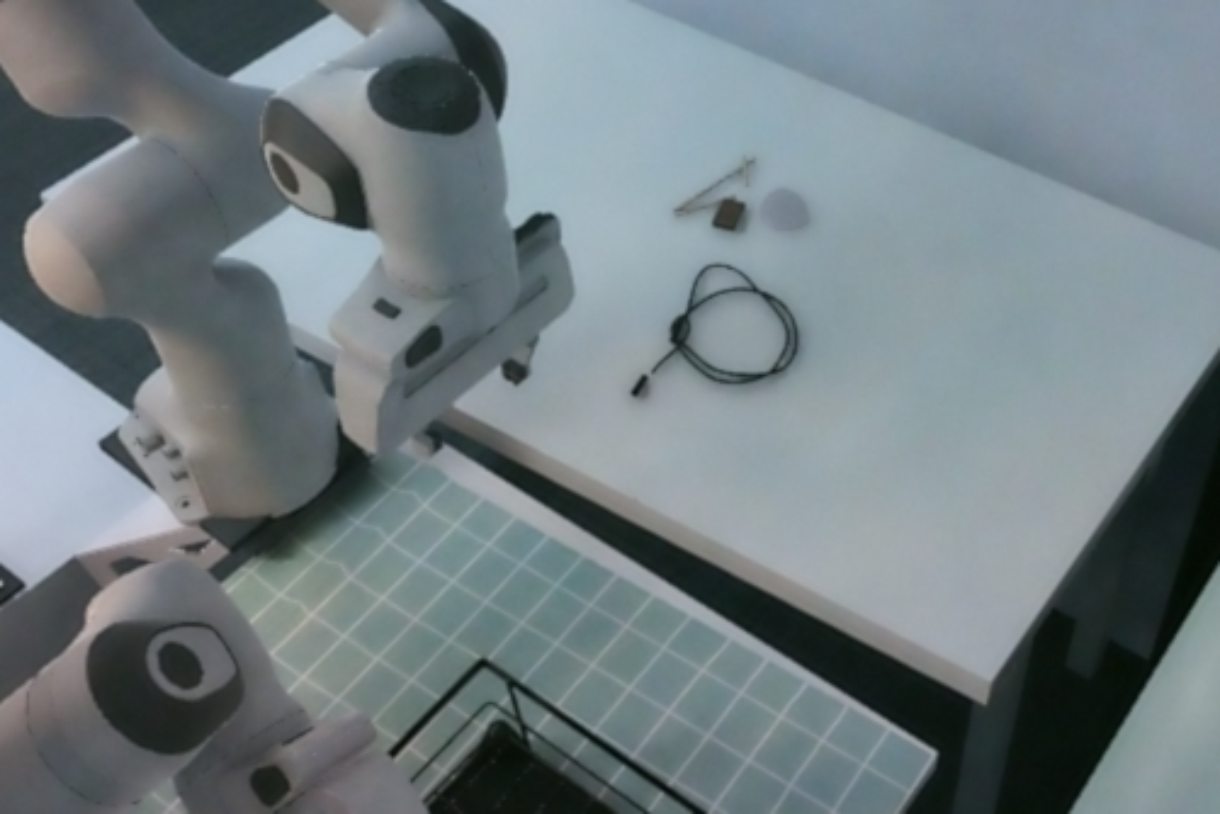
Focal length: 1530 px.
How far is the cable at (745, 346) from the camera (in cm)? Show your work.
True span: about 13.5 cm
Endpoints: (680, 314), (787, 367)
Apparent span = sqrt((787 - 680)^2 + (367 - 314)^2) = 119 px
Distance = focal length * true span / apparent span = 1530 * 13.5 / 119 = 173.6 cm
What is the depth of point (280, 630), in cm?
137.1
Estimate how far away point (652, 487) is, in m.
1.499
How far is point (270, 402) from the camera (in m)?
1.365
